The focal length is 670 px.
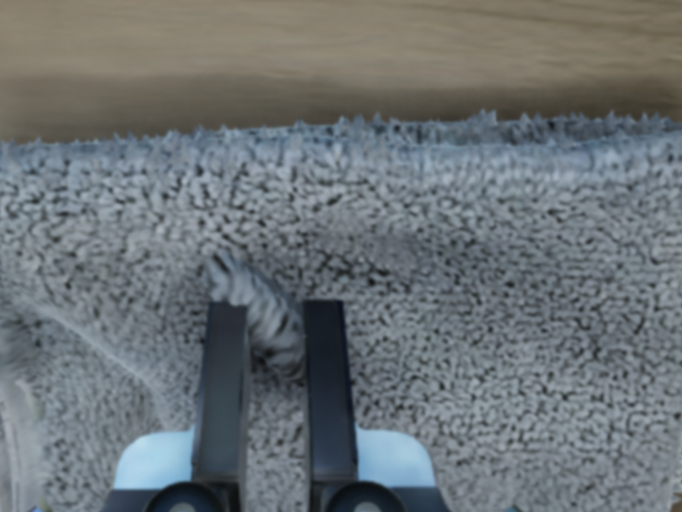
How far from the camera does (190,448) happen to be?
105mm

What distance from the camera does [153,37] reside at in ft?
0.463

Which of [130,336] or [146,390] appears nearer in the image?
[130,336]

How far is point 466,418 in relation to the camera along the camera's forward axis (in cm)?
15.1

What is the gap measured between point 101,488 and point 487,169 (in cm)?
13.2

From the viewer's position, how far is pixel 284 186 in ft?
0.418

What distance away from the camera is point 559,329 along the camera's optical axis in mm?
150

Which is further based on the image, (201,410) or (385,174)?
(385,174)

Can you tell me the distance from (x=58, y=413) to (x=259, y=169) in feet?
0.307

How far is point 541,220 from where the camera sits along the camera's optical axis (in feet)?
0.437

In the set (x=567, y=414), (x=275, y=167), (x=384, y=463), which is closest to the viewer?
(x=384, y=463)

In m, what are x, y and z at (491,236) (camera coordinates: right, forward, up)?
(0.030, 0.136, 0.004)

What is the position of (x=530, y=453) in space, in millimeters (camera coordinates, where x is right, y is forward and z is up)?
(42, 157, -44)

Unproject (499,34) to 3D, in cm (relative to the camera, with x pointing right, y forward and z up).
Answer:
(3.5, 14.8, 4.9)

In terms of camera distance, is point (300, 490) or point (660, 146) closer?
point (660, 146)

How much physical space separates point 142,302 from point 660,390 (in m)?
0.114

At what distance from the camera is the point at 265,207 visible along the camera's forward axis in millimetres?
128

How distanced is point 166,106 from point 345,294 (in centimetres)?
5.8

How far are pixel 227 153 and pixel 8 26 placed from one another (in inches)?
2.39

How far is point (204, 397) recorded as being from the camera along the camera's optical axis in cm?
10.9

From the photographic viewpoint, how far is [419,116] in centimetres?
15.3

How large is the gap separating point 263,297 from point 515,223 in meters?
0.051

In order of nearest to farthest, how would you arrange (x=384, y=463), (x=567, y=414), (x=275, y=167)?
1. (x=384, y=463)
2. (x=275, y=167)
3. (x=567, y=414)
